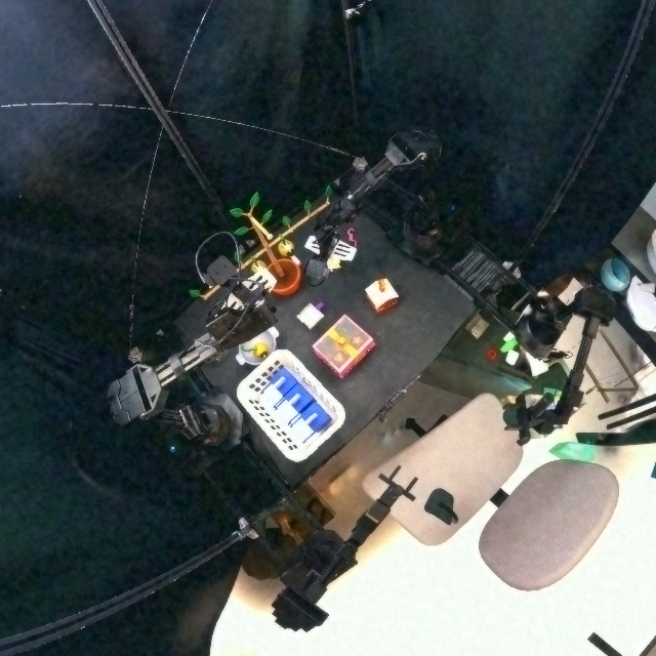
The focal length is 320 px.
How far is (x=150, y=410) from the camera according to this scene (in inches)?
19.86

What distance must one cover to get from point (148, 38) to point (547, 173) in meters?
0.975

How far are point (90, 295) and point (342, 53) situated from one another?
42.32 inches

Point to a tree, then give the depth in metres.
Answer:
(287, 274), 1.028 metres

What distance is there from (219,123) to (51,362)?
2.471 feet

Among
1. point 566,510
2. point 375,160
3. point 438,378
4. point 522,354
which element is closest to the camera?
point 566,510

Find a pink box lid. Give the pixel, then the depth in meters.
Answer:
(333, 351), 0.914 meters

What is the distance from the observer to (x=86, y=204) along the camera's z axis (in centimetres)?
58.3

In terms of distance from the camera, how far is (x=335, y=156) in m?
1.114

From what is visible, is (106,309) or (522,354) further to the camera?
(522,354)

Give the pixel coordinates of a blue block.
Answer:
(312, 413)

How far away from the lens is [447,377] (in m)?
1.345

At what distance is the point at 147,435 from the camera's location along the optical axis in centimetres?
82.9

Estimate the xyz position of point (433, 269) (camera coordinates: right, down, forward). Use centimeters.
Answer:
(35.6, -20.0, 103.0)

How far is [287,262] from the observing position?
1.043 meters

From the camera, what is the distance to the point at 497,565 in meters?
0.678

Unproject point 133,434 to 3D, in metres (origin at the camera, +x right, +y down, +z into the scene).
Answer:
(-0.563, 0.308, 0.774)

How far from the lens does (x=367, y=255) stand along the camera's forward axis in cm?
107.8

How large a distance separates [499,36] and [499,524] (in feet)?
4.601

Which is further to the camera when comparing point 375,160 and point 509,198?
point 375,160
